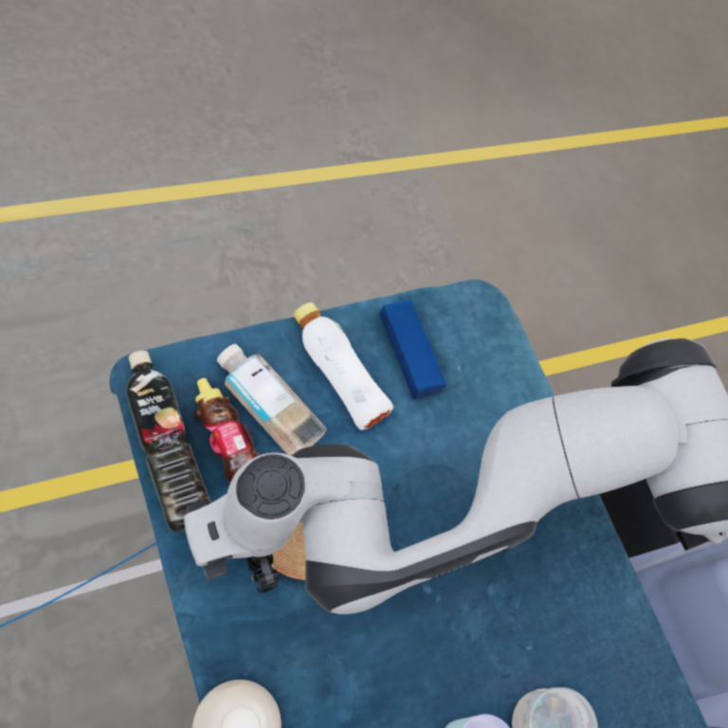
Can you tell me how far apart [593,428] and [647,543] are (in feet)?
2.295

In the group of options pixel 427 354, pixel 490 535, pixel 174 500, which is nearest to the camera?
pixel 490 535

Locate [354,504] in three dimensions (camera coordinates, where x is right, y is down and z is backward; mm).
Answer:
(-11, 154, -832)

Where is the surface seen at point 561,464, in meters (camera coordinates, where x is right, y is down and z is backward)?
(0.197, 0.100, -0.761)

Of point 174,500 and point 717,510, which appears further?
point 174,500

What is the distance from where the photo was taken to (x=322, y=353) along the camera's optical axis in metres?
1.205

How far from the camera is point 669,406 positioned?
2.634 feet

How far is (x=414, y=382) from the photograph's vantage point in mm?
1246

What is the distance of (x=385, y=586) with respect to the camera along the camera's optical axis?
80.3 cm

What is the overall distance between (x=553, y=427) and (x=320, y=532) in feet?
0.891

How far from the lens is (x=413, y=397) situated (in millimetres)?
1264

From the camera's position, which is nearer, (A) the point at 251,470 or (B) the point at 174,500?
(A) the point at 251,470

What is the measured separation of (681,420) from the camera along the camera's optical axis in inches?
31.51

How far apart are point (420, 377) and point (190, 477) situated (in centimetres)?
40.6

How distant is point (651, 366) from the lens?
2.687 ft

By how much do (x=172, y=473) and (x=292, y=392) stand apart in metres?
0.221

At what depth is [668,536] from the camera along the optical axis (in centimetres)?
129.0

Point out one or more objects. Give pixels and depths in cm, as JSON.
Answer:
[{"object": "brown sauce bottle", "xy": [212, 415], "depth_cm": 113.2}, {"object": "clear bottle", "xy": [271, 398], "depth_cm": 115.7}, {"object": "large dark bottle", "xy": [159, 426], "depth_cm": 109.0}, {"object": "dark blue box", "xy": [401, 334], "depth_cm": 127.5}, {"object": "white bottle", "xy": [343, 369], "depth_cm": 119.7}]
